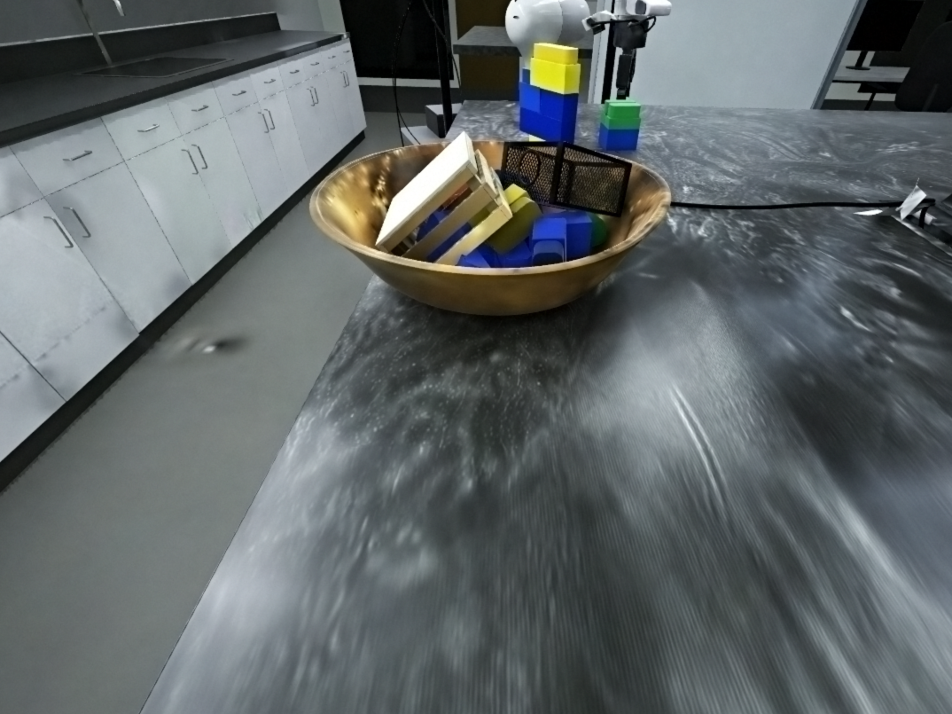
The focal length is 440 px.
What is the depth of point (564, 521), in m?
0.27
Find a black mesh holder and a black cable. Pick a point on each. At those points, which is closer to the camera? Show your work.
Black mesh holder: at (558, 148), depth ≈ 43.7 cm
Black cable: at (908, 204), depth ≈ 59.6 cm
Compare the depths: 43.7 < 59.6
Answer: black mesh holder
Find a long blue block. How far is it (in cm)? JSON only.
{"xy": [530, 119], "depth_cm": 80.4}
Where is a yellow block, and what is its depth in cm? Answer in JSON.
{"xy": [554, 74], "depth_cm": 71.6}
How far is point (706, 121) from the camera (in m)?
1.11
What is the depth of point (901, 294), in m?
0.49
